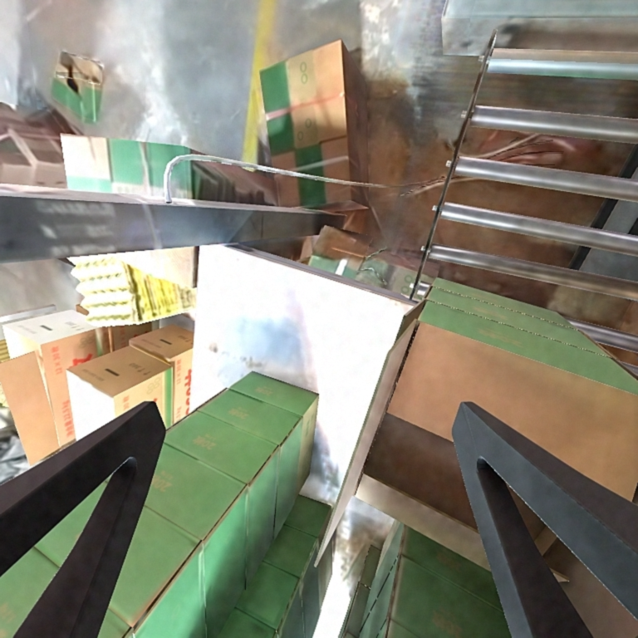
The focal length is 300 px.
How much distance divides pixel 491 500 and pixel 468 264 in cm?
51.3

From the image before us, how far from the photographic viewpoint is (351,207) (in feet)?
3.851

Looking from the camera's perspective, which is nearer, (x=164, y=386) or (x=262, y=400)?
(x=262, y=400)

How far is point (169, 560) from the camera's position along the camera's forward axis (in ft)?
1.111

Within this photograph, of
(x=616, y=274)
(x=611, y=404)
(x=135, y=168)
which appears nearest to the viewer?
(x=611, y=404)

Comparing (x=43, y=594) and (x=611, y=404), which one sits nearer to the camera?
(x=43, y=594)

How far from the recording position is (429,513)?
11.42 inches

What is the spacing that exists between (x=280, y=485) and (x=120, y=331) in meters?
1.581

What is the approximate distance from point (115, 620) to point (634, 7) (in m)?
0.884

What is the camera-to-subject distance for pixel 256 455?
492 mm

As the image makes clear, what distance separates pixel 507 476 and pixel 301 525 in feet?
2.576

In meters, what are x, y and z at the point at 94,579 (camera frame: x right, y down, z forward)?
(-0.049, 0.057, 0.066)

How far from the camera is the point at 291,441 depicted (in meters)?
0.557

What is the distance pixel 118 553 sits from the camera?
0.073 metres

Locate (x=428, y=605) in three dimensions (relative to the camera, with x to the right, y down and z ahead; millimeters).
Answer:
(152, 398, 421)

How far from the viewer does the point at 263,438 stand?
53.0cm

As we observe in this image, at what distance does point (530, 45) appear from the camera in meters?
0.460
